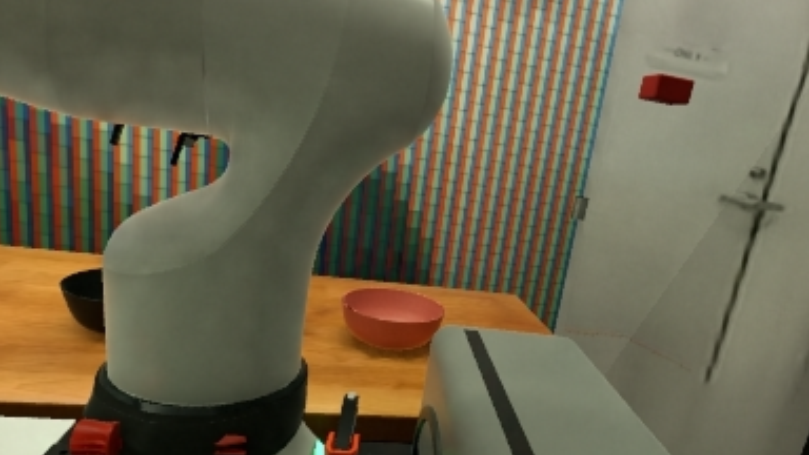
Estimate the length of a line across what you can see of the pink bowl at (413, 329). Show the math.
Real size ≈ 15.5 cm
Opposite edges: (343, 319), (442, 319)
Apparent size = 442 - 343 = 99 px
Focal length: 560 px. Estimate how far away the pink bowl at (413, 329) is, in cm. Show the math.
Distance from the camera = focal length * real size / apparent size = 560 * 15.5 / 99 = 87.7 cm
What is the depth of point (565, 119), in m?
1.489
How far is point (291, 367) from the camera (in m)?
0.346
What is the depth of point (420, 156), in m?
1.431
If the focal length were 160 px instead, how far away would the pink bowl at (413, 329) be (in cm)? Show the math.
Distance from the camera = focal length * real size / apparent size = 160 * 15.5 / 99 = 25.1 cm
